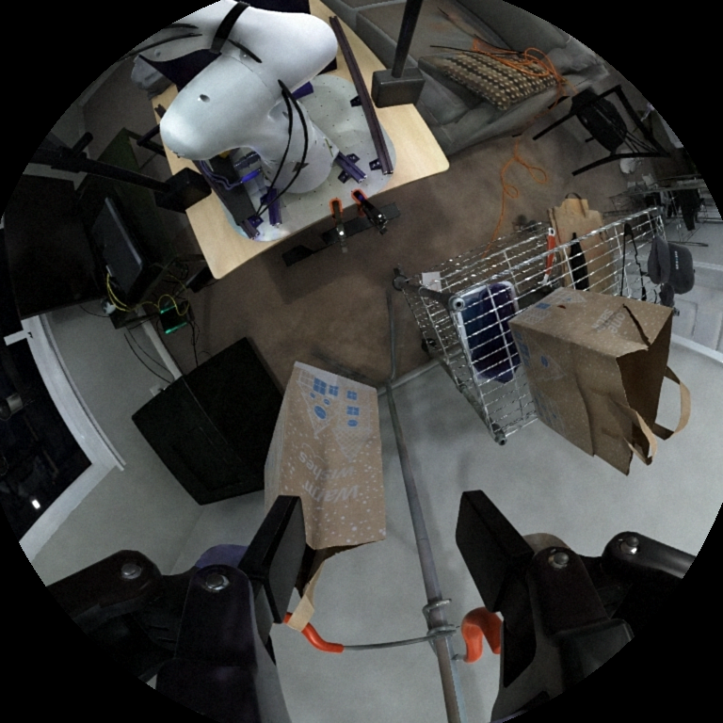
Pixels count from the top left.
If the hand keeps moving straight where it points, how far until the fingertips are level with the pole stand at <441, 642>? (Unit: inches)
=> 6.3 inches
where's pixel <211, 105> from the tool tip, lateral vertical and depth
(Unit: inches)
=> 6.5 inches to the left, 12.6 inches up, 3.1 inches forward
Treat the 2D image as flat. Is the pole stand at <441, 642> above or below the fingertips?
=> below
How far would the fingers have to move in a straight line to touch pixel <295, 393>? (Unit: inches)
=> 13.8 inches
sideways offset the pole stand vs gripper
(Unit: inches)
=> 4.7 inches to the right
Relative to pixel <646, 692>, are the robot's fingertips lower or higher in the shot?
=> higher
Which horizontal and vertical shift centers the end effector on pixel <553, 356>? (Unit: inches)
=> 12.8 inches to the right, 2.3 inches up
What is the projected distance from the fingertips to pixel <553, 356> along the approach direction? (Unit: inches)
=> 11.8 inches
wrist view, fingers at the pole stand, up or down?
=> down
